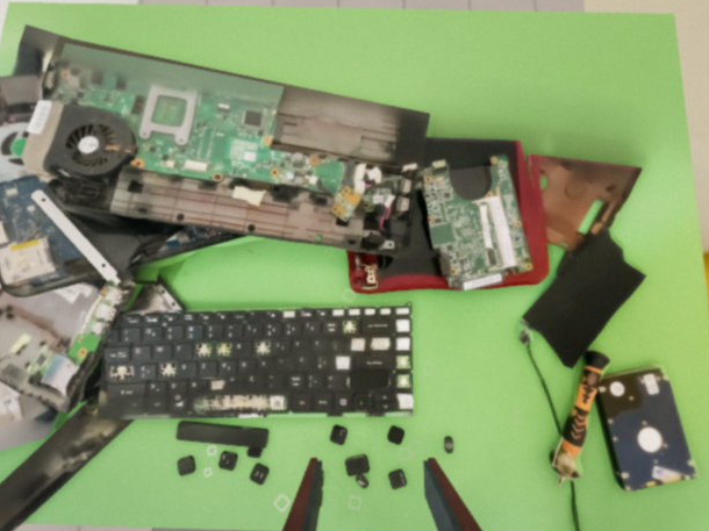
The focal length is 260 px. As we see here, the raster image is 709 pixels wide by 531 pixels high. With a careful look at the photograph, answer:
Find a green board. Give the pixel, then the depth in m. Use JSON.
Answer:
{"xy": [475, 249], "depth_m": 0.266}

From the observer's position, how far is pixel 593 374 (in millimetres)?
256

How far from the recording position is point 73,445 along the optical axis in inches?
9.96

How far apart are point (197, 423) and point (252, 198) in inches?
9.08

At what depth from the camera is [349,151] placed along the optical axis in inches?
10.18

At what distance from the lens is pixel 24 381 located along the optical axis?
0.24 meters

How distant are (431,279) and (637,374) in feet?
0.74

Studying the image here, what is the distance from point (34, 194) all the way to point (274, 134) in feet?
0.72

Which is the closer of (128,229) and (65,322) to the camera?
(128,229)

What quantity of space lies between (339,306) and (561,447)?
0.25 m

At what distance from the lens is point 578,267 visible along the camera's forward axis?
10.99 inches

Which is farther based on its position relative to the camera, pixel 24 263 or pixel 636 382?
pixel 636 382

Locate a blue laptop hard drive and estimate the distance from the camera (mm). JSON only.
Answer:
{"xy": [629, 432], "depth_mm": 256}

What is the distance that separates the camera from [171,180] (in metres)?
0.23

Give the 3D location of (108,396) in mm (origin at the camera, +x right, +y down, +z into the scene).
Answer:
(-239, 128, 250)

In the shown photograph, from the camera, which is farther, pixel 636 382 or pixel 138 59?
pixel 636 382

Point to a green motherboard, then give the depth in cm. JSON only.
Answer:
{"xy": [259, 129], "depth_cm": 24.4}

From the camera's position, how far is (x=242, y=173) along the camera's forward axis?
0.768 feet

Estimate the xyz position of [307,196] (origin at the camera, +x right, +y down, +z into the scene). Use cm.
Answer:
(-4.4, -6.4, 24.0)

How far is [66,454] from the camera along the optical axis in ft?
0.83
